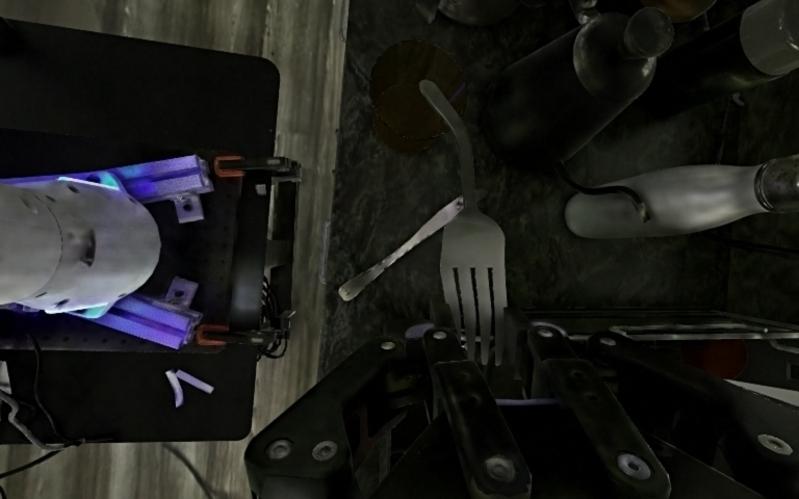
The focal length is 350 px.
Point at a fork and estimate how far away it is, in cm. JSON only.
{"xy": [465, 247], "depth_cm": 15.8}
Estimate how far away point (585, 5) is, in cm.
35.3
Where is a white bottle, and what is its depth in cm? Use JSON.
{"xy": [677, 198], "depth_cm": 32.5}
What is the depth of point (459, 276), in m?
0.154
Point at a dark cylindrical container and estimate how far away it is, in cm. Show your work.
Location: (697, 60)
Edge pixels: (691, 39), (724, 97)
Span in the image = sqrt((724 - 691)**2 + (97 - 39)**2) = 67 px
Physical span ~ 8.3 cm
Depth = focal length * physical span / span in the image = 350 * 8.3 / 67 = 43.4 cm
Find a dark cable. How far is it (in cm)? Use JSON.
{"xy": [36, 397], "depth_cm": 47.0}
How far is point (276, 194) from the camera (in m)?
1.187
